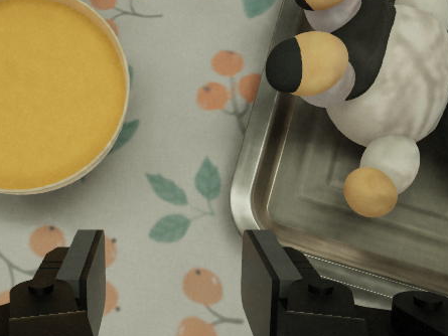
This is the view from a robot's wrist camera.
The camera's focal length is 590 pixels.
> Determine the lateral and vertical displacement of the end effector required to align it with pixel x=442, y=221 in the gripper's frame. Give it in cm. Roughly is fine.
right 16 cm and down 5 cm
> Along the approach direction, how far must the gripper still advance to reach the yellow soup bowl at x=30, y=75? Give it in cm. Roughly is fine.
18 cm
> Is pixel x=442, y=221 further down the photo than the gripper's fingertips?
no
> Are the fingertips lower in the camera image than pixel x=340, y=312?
no
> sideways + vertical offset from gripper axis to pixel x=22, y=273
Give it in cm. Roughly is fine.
left 8 cm and down 7 cm
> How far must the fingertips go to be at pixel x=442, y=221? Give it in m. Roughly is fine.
0.25 m
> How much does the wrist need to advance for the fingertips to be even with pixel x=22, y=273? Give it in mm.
180 mm
